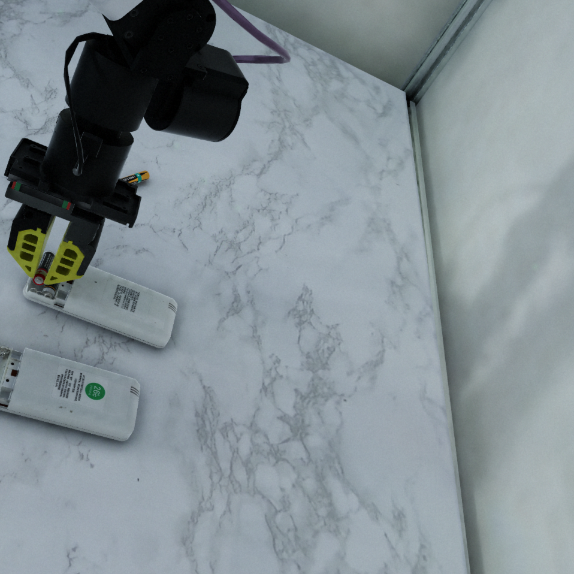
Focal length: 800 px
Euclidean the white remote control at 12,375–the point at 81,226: 12.5 centimeters
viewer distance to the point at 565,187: 84.6 centimeters
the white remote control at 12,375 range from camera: 60.8 centimeters
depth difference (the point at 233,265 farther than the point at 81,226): 22.6 centimeters
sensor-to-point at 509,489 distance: 74.2 centimeters
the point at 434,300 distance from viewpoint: 99.5 centimeters
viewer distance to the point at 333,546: 66.4 centimeters
